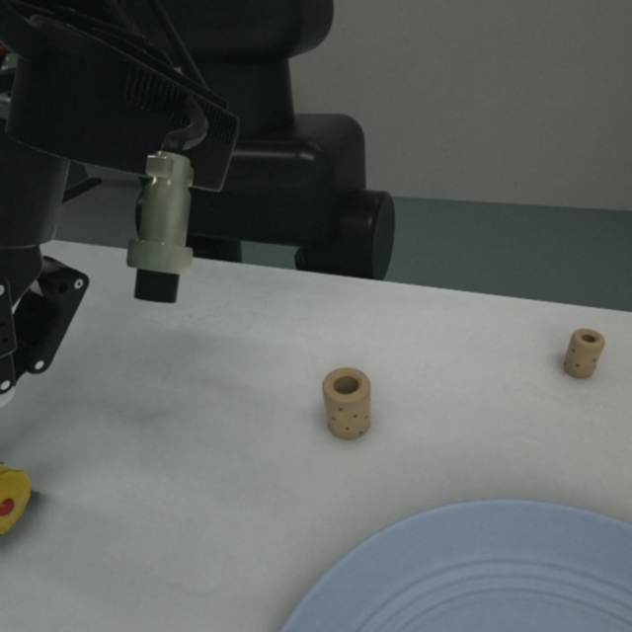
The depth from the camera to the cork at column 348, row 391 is 25.0 centimeters.
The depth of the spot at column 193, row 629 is 18.1 centimeters.
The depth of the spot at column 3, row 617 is 19.0 centimeters.
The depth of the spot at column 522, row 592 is 17.7 centimeters.
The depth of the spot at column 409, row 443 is 24.2 centimeters.
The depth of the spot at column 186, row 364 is 30.9 centimeters.
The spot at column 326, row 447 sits 24.4 centimeters from the camera.
